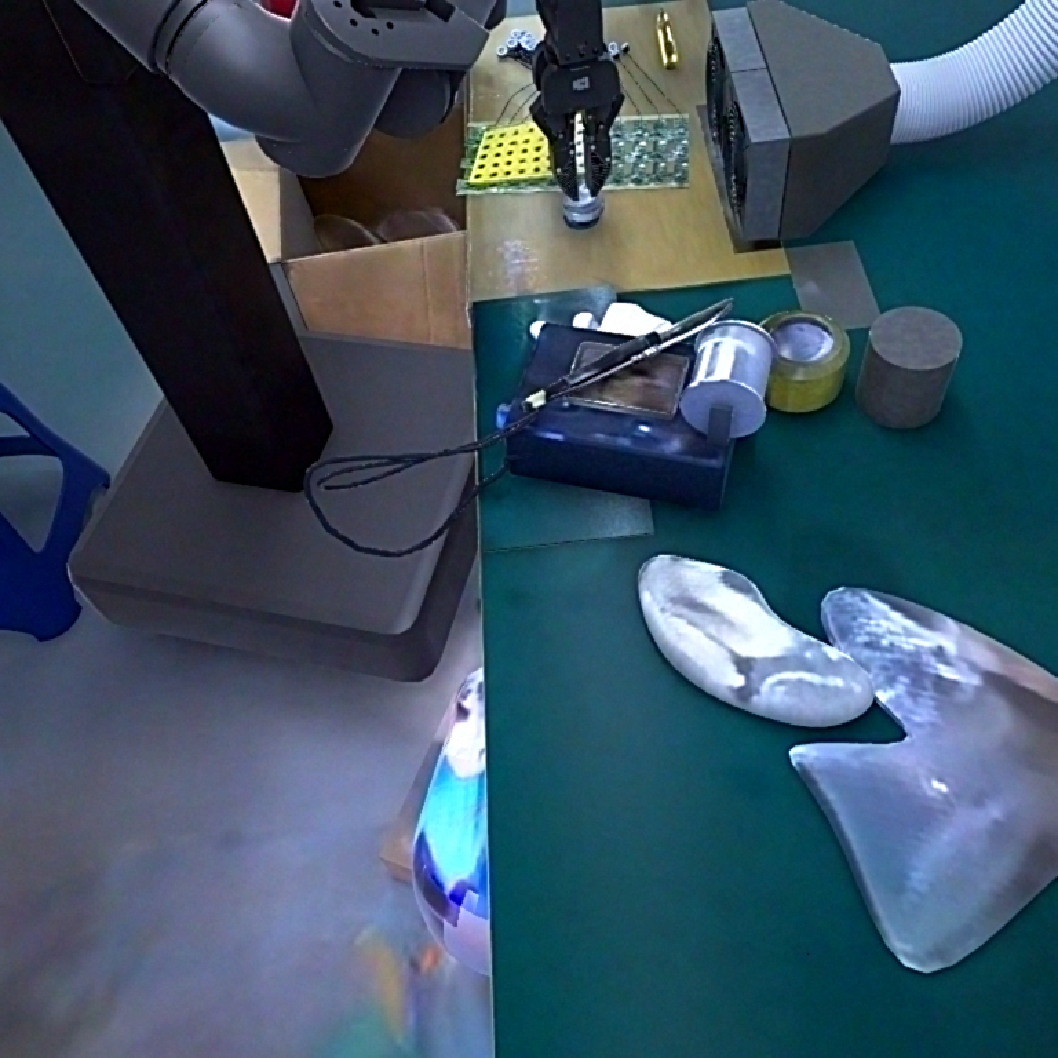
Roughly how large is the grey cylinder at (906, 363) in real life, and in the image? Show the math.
Physical size ≈ 11.0 cm
Endpoints: (886, 427), (925, 308)
Size in pixels = √((925 - 886)² + (427 - 308)²) = 125 px
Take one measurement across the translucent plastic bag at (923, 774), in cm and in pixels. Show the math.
Physical size ≈ 28.0 cm
Endpoints: (923, 606), (923, 972)
Size in pixels = 972 - 606 = 366 px
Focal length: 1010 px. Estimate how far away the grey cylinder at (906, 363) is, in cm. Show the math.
Distance from the camera = focal length · physical size / size in pixels = 1010 · 11.0 / 125 = 88.9 cm
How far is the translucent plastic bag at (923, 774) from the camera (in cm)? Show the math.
Distance from the camera = focal length · physical size / size in pixels = 1010 · 28.0 / 366 = 77.3 cm
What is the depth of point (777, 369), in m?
0.92
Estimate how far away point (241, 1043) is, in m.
1.39
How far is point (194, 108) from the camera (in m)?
1.16
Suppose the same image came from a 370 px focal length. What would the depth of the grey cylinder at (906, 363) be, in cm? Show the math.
Distance from the camera = focal length · physical size / size in pixels = 370 · 11.0 / 125 = 32.6 cm
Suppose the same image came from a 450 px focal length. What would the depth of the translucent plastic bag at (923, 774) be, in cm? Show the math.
Distance from the camera = focal length · physical size / size in pixels = 450 · 28.0 / 366 = 34.4 cm
